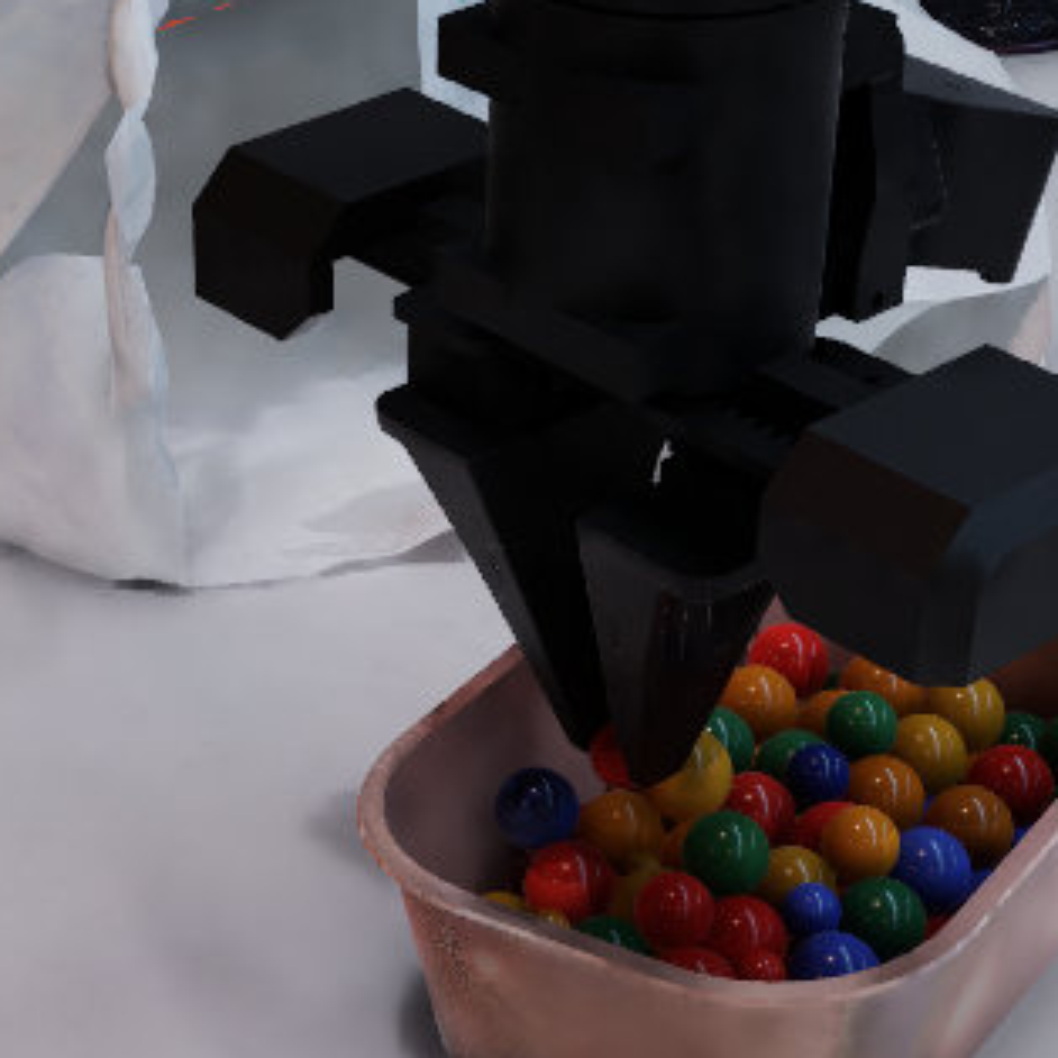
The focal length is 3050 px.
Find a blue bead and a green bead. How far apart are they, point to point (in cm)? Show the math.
Blue bead: pixel (523, 800), depth ≈ 59.0 cm
Green bead: pixel (860, 712), depth ≈ 60.2 cm
Gap in the image plane ≈ 6.9 cm
Depth gap = 60.2 - 59.0 = 1.2 cm
Straight-line distance = sqrt(gap in the image plane^2 + depth gap^2) = sqrt(6.9^2 + 1.2^2) = 7.0 cm
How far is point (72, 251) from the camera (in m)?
0.913
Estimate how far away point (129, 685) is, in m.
0.701
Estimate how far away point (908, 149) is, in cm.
50.5
